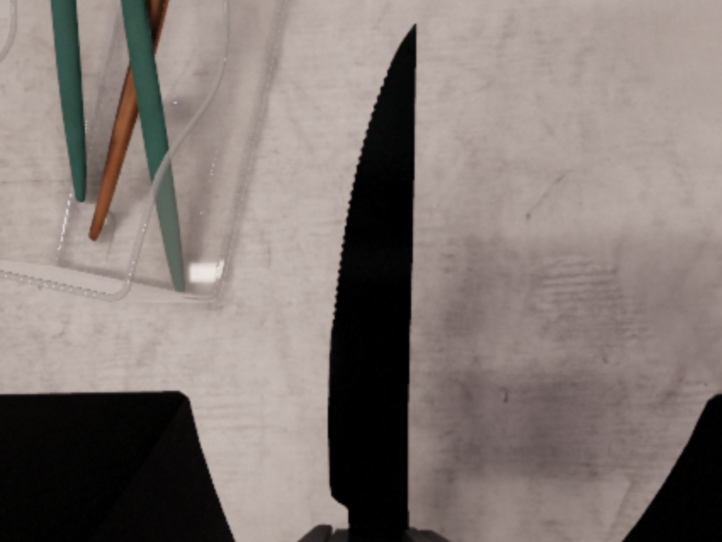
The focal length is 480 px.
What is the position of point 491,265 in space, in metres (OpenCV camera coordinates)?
(0.050, -0.002, 0.184)

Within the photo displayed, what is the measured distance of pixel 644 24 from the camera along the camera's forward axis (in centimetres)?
18.6

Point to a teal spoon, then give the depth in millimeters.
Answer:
(138, 28), 158 millimeters

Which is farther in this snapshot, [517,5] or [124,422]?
[517,5]

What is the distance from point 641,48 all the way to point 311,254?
0.15m

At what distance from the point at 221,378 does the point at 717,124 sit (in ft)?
0.70

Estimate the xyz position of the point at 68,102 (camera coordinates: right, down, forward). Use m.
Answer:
(-0.111, -0.064, 0.182)

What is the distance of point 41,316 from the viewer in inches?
7.92

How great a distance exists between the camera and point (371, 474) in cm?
11.3

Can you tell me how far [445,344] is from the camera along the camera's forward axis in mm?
184

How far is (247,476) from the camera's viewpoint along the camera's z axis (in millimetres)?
187

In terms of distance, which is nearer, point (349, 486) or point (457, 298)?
point (349, 486)

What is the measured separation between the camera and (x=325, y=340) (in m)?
0.19

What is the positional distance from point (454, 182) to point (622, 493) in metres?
0.13

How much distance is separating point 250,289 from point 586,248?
0.429 feet

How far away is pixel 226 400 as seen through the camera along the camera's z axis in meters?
0.19

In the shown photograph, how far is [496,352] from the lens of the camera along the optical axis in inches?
7.14

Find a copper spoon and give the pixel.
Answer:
(123, 124)

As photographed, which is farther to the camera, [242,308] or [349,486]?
[242,308]

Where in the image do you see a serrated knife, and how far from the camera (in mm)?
(369,378), 112 mm
